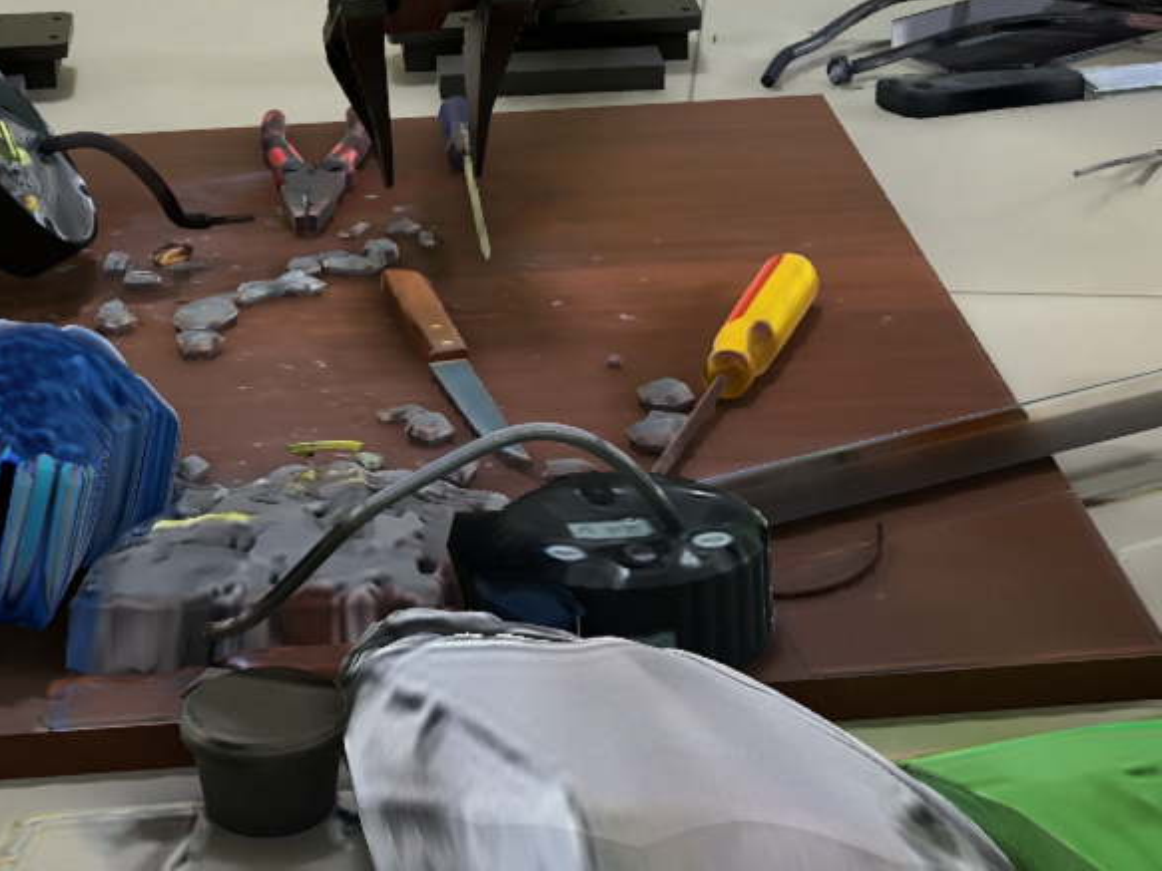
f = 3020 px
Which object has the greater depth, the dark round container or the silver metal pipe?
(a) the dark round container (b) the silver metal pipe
b
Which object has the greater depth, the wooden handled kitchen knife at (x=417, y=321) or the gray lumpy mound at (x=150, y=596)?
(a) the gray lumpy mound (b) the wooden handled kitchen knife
b
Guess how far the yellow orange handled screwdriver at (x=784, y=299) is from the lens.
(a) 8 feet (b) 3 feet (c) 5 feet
c
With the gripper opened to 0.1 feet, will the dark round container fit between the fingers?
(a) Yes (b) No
b
